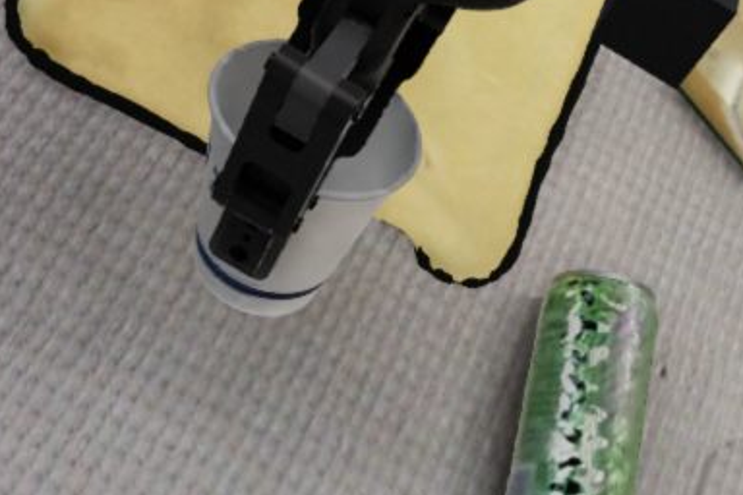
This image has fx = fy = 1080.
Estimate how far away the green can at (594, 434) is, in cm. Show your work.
True size ≈ 5.6 cm
Edge pixels: (518, 420), (641, 443)
Size in pixels = √((641 − 518)² + (443 − 420)²) = 125 px
Depth = focal length × true size / size in pixels = 1080 × 5.6 / 125 = 48.4 cm
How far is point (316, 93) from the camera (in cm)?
27.1
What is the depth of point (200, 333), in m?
0.500
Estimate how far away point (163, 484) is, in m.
0.471
